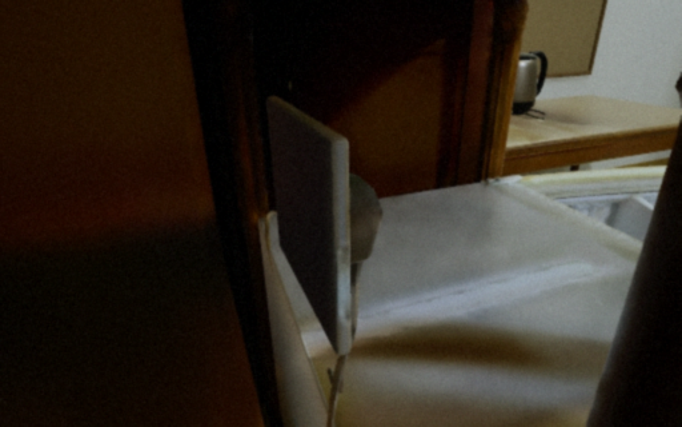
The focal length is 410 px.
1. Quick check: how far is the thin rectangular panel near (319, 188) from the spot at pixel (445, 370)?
about 238 millimetres
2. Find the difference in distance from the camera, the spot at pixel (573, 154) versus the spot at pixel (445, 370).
about 862 millimetres
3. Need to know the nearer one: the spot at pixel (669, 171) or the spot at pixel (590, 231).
the spot at pixel (669, 171)
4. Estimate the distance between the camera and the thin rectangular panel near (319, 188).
about 167 millimetres
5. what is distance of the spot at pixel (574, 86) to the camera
about 1768 millimetres
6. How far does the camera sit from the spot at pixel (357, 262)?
about 207 millimetres
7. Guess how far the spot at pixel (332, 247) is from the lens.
about 164 millimetres
